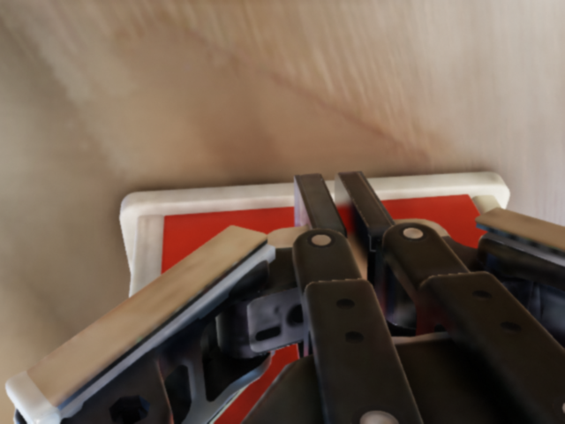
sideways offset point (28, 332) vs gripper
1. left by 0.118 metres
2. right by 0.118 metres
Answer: 1
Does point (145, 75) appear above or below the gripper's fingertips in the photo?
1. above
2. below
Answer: 1
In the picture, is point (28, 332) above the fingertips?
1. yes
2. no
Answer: 2
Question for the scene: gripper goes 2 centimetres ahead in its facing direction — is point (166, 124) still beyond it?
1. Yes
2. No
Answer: 1
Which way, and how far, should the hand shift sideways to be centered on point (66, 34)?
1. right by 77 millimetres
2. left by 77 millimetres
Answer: 2
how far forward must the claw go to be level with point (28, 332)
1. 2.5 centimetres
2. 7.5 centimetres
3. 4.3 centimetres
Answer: 2
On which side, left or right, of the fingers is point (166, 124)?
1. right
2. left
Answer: 2
